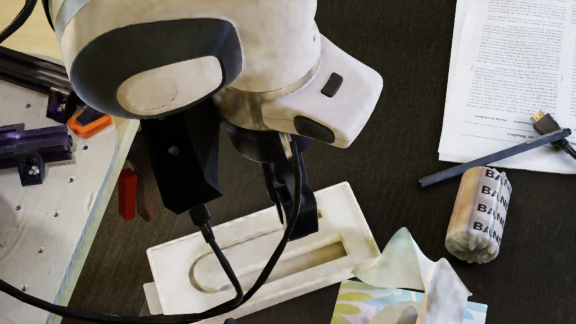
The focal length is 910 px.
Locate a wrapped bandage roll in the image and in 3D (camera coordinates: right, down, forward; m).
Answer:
(472,224), at (0.164, 0.055, 0.809)

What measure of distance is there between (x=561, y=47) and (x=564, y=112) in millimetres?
85

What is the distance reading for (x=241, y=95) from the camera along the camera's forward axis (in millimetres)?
652

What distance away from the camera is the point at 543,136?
0.888 metres

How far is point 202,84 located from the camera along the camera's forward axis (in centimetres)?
59.6

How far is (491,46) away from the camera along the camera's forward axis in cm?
98.3

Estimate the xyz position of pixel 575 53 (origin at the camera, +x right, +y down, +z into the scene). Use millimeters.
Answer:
(304, -115, 965)

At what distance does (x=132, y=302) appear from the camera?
1.670m

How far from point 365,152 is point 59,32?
1.343 ft

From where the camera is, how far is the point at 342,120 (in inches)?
25.75

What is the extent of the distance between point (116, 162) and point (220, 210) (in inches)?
4.66

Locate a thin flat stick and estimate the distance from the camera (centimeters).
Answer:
(483, 162), 88.9 centimeters

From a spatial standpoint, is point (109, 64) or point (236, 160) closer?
point (109, 64)

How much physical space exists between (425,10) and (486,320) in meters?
0.378

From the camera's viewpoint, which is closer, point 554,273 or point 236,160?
point 554,273

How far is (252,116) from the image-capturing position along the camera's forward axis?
2.199ft

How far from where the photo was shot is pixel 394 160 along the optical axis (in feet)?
3.011

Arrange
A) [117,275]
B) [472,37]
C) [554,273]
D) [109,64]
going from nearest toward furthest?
[109,64]
[554,273]
[472,37]
[117,275]

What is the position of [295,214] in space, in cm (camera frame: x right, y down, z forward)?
(0.6, 3.9, 66.9)
